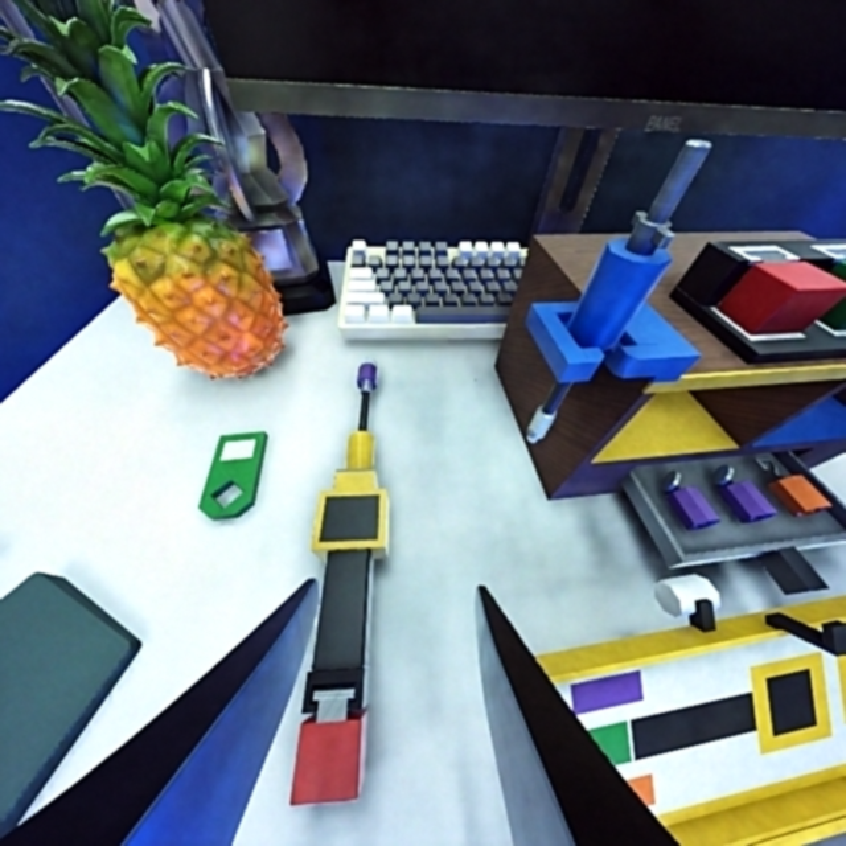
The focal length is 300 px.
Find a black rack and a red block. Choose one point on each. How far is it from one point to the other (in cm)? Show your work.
Black rack: at (725, 255), depth ≈ 13.5 cm
Red block: at (327, 756), depth ≈ 12.1 cm
Offset in the image plane ≈ 27.4 cm
Depth offset = 13.5 - 12.1 = 1.4 cm
Straight-line distance = √(offset in the image plane² + depth offset²) = √(27.4² + 1.4²) = 27.4 cm
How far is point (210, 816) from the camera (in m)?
0.053
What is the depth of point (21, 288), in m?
0.273
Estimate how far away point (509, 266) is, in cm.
33.8
